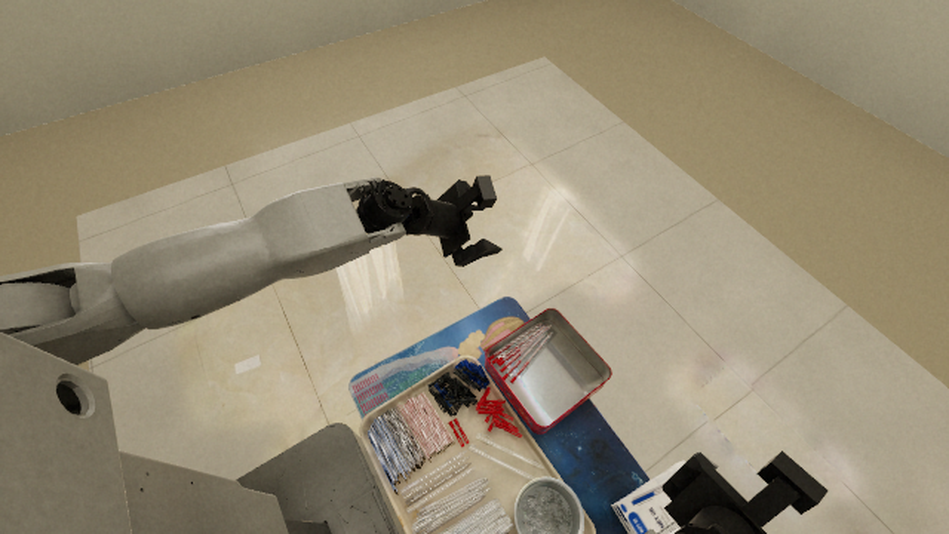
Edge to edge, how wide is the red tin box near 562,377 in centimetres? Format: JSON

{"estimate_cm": 20.1}

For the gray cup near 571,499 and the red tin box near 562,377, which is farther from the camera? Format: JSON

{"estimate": "red tin box"}

